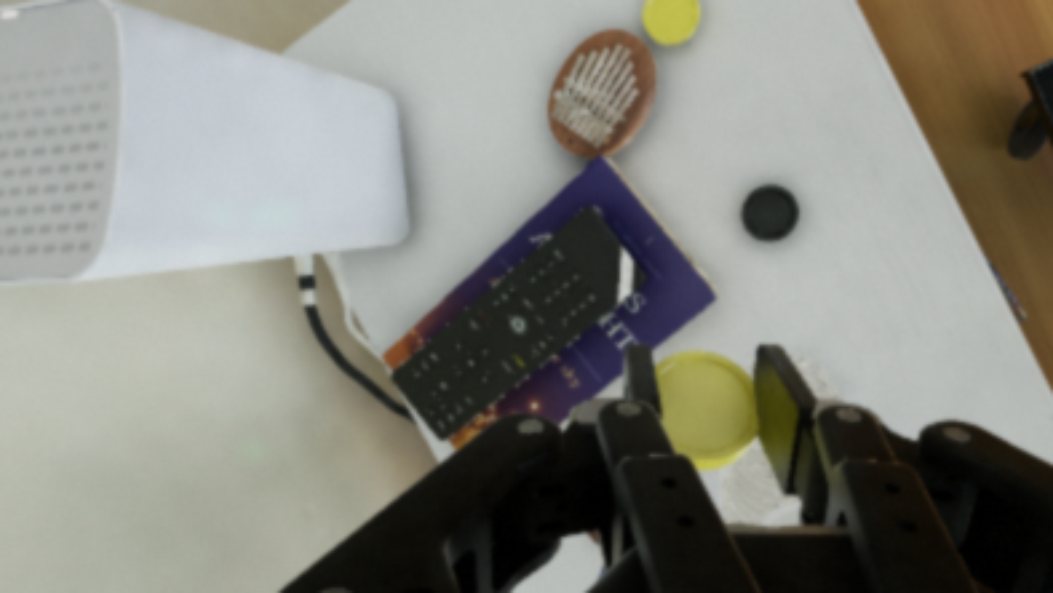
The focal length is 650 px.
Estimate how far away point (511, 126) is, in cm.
40.1
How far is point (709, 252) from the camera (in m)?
0.390
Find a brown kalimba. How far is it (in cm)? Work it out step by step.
Location: (616, 70)
Edges: (572, 154), (632, 34)
Span in pixels = √((632 - 572)² + (154 - 34)²) = 134 px
Actual span ≈ 7.3 cm
Depth = focal length × actual span / span in pixels = 650 × 7.3 / 134 = 35.4 cm
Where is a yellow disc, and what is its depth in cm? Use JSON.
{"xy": [664, 6], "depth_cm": 36.5}
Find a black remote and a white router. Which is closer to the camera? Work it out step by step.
Black remote: pixel (447, 385), depth ≈ 37.9 cm
White router: pixel (180, 150), depth ≈ 24.9 cm
Compare the depths: 24.9 < 37.9
Closer: white router
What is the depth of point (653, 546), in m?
0.085
